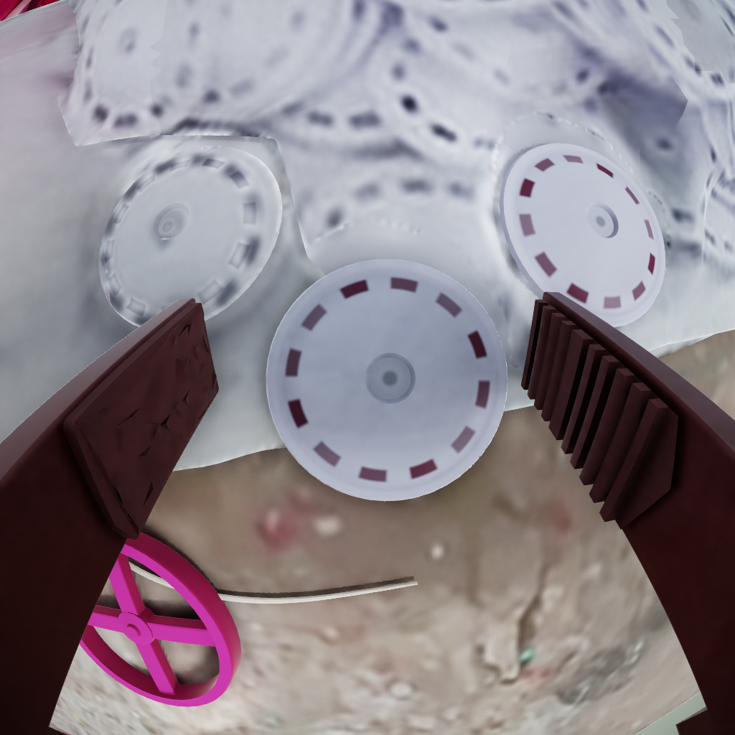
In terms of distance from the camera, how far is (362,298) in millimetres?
79

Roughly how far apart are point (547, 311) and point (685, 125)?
3.16 inches

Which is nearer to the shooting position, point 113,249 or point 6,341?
point 6,341

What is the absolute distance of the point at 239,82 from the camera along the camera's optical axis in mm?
75

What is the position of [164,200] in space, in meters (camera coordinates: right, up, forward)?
(-0.050, 0.041, 0.077)

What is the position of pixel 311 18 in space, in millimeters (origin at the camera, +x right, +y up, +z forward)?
(-13, 83, 63)

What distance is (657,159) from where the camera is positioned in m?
0.08

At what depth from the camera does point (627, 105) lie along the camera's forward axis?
79 mm

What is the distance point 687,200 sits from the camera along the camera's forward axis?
0.255 ft

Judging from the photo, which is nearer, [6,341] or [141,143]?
[6,341]

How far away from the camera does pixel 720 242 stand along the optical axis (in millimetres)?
86

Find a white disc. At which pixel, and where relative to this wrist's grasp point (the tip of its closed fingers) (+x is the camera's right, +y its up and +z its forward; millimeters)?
(344, 387), offset (-5, -9, -2)

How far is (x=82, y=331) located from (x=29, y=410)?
2.4cm

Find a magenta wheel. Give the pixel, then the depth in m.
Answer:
(165, 685), 0.078 m

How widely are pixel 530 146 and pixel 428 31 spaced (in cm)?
4.2

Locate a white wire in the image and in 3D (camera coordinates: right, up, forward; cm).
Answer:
(303,598), at (-1.6, -5.9, 8.4)

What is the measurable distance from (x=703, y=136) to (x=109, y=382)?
154mm

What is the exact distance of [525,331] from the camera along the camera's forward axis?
0.08m

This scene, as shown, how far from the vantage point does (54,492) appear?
1.23 inches
